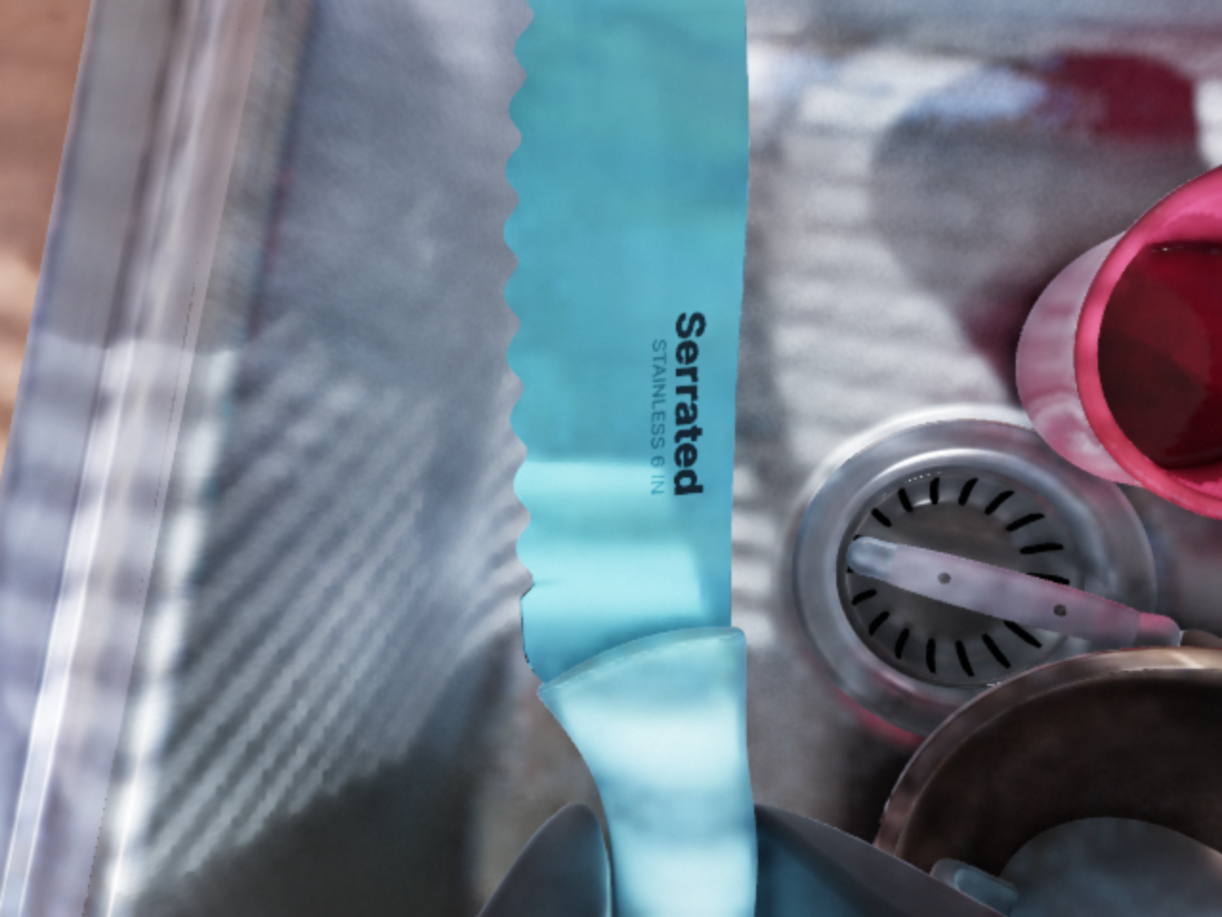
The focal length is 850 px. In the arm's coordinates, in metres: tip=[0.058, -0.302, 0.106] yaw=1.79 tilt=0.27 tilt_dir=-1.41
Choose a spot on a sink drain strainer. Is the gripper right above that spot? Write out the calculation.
Sink drain strainer: pixel (820, 616)
Going straight down, the gripper lands at: (691, 647)
Gap right in the image ~ 0.045 m
Gap up in the image ~ 0.014 m
Image right, in the arm's axes = (cos(yaw), sin(yaw)) = (cos(1.79), sin(1.79)) = (-0.217, 0.976)
Image up, in the arm's axes = (-sin(yaw), cos(yaw)) = (-0.976, -0.217)
Move = gap right * image right + gap up * image up = 0.045 * (-0.217, 0.976) + 0.014 * (-0.976, -0.217) = (-0.023, 0.041) m
Goal = tip + move = (0.058, -0.302) + (-0.023, 0.041) = (0.035, -0.261) m
Length of the move = sqrt((-0.023)**2 + 0.041**2) = 0.047 m
Lined up (within 0.02 m)? 0.047 >= 0.02, so no
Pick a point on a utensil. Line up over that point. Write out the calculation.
Utensil: pixel (1014, 589)
Going straight down, the gripper lands at: (691, 647)
Gap right in the image ~ 0.106 m
Gap up in the image ~ 0.027 m
Image right, in the arm's axes = (cos(yaw), sin(yaw)) = (cos(1.79), sin(1.79)) = (-0.217, 0.976)
Image up, in the arm's axes = (-sin(yaw), cos(yaw)) = (-0.976, -0.217)
Move = gap right * image right + gap up * image up = 0.106 * (-0.217, 0.976) + 0.027 * (-0.976, -0.217) = (-0.049, 0.098) m
Goal = tip + move = (0.058, -0.302) + (-0.049, 0.098) = (0.009, -0.204) m
Length of the move = sqrt((-0.049)**2 + 0.098**2) = 0.110 m
Already lined up (within 0.02 m)? 0.110 >= 0.02, so no
